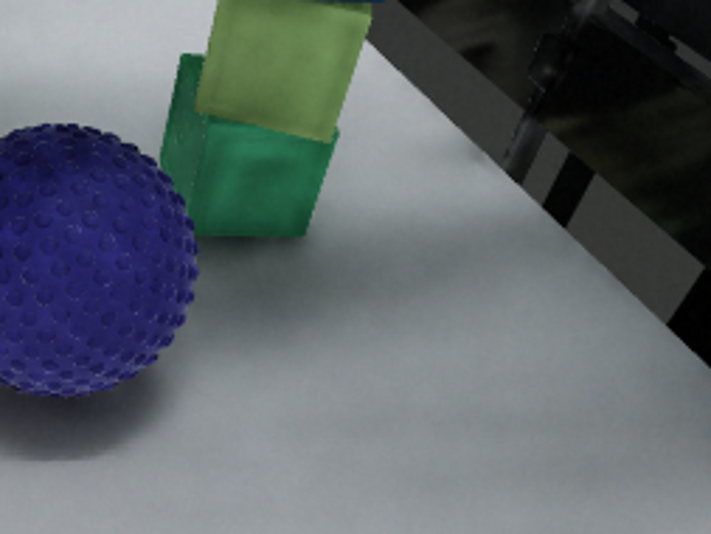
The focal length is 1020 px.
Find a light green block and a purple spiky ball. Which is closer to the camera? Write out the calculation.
Light green block: pixel (257, 51), depth ≈ 36.9 cm
Purple spiky ball: pixel (37, 237), depth ≈ 27.9 cm
Depths: 27.9 < 36.9
Answer: purple spiky ball
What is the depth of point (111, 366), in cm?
30.0
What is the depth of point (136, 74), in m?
0.506
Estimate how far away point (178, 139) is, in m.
0.426
